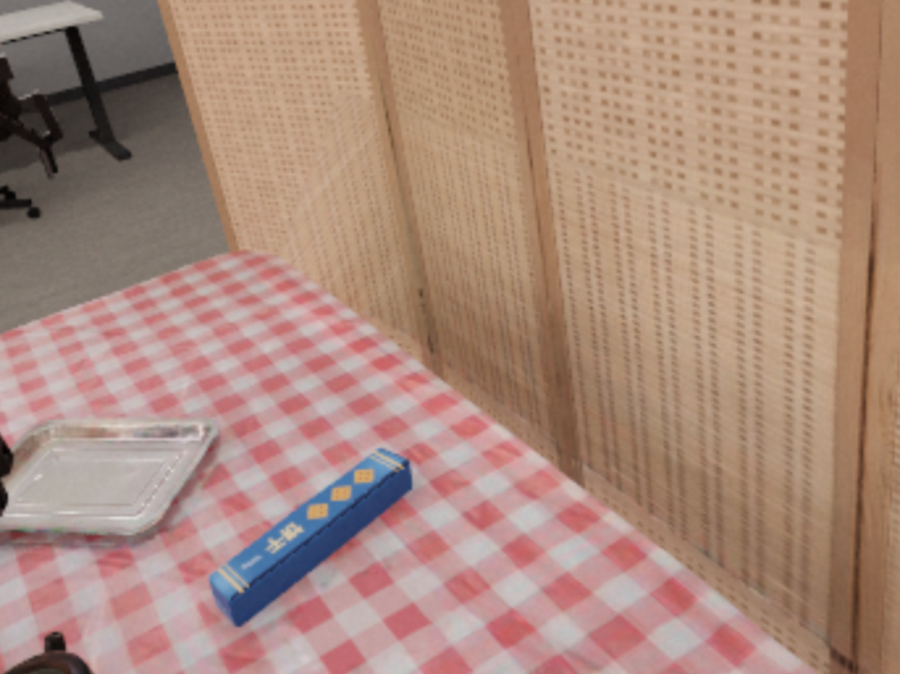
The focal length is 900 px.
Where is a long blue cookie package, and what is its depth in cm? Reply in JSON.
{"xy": [247, 573], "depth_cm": 78.9}
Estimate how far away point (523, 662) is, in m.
0.713
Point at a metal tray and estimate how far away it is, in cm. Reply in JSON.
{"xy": [77, 481], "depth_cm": 100.1}
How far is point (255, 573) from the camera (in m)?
0.788
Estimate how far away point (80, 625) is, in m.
0.812
